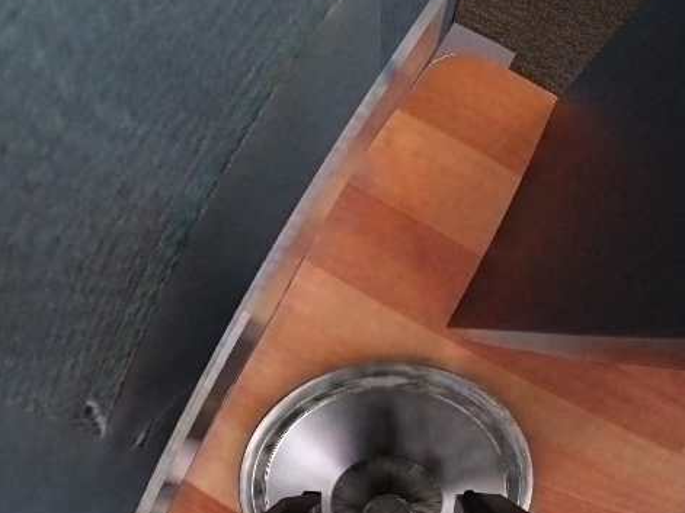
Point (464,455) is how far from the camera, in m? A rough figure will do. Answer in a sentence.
The distance between the lens and point (464,455) is 0.12 m.
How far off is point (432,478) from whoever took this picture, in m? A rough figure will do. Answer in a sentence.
Seen from the camera, point (432,478) lies at a depth of 0.12 m.
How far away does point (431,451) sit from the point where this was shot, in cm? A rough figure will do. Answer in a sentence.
In this image, the depth of point (431,451) is roughly 12 cm.
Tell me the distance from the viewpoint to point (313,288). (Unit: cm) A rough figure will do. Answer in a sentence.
Point (313,288) sits 13 cm from the camera.
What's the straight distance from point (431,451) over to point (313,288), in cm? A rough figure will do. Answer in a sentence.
From point (431,451) to point (313,288) it is 6 cm.
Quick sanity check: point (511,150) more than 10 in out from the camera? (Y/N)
N.
